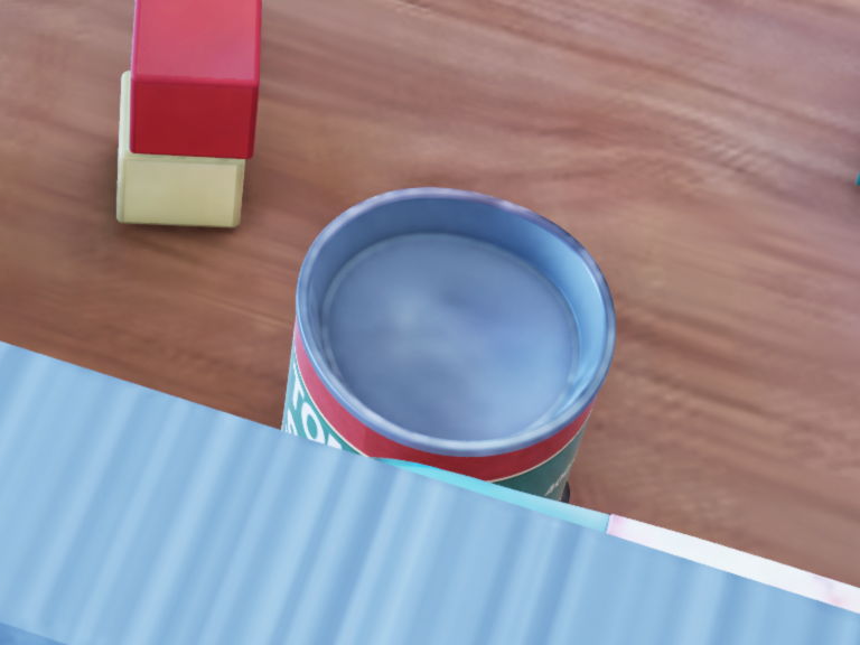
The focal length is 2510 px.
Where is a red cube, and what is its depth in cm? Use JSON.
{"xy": [209, 71], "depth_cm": 59.8}
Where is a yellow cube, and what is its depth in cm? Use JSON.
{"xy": [216, 202], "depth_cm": 63.4}
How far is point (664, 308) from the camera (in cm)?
63.9
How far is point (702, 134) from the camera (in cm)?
67.4
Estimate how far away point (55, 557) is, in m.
0.229
